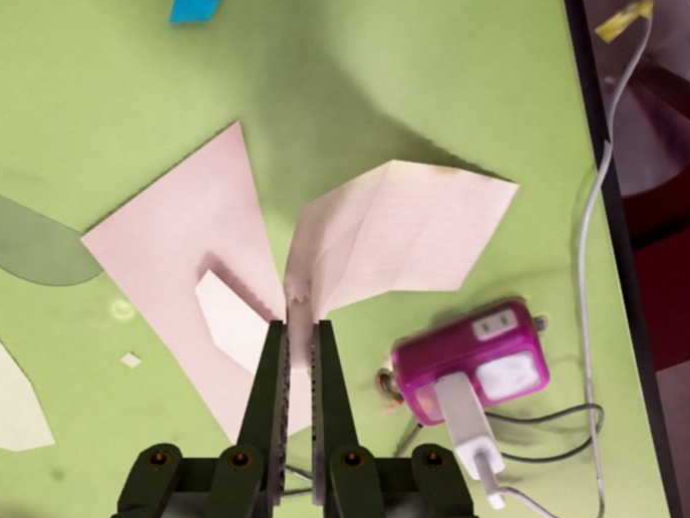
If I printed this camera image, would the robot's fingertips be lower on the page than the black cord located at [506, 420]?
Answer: No
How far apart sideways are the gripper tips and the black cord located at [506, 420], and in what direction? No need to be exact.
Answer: 0.15 m right
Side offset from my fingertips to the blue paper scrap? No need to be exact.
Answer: 0.06 m left
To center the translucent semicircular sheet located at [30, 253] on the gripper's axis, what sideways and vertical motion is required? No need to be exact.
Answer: 0.18 m left, 0.01 m down
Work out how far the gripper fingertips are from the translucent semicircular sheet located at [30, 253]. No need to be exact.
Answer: Roughly 0.22 m
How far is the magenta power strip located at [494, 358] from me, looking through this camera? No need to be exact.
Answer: Roughly 0.33 m
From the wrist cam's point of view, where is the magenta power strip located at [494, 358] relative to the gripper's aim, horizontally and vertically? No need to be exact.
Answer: 0.13 m right, 0.08 m down
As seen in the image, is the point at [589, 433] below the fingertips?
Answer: Yes
